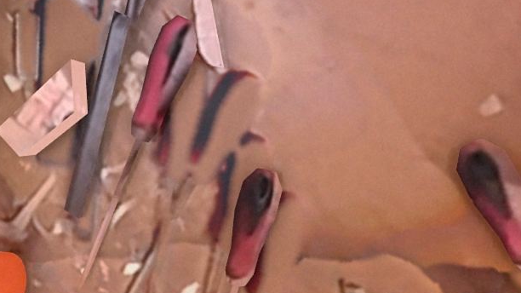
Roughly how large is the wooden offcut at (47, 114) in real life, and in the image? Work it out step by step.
Actual size ≈ 5.0 cm
Edges: (12, 149), (85, 79)
Apparent size = sqrt((85 - 12)^2 + (149 - 79)^2) = 101 px
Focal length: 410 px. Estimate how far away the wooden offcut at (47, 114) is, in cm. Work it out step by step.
Depth = focal length * actual size / apparent size = 410 * 5.0 / 101 = 20.3 cm
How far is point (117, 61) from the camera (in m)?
0.194
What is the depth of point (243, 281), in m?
0.199
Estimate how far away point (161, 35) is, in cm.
19.1
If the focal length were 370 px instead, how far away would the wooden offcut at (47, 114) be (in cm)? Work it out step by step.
Depth = focal length * actual size / apparent size = 370 * 5.0 / 101 = 18.3 cm
